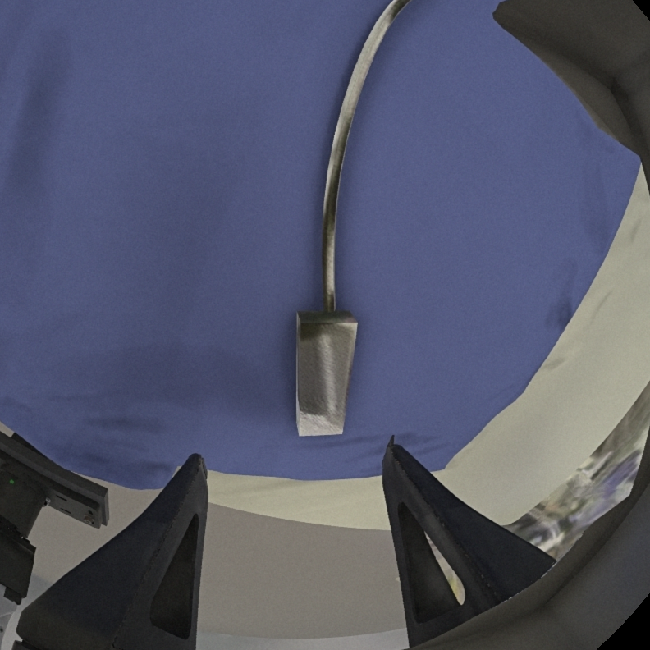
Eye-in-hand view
| estimated depth of the grey block at (324,378) | 14.9cm |
| sensor-to-point (16,437) distance | 21.7cm |
| sensor-to-point (500,264) distance | 14.8cm |
| Euclidean the grey block at (324,378)–point (574,188) | 17.6cm |
| greater camera distance (point (325,6), point (574,188)) | point (574,188) |
| point (104,344) depth | 13.4cm |
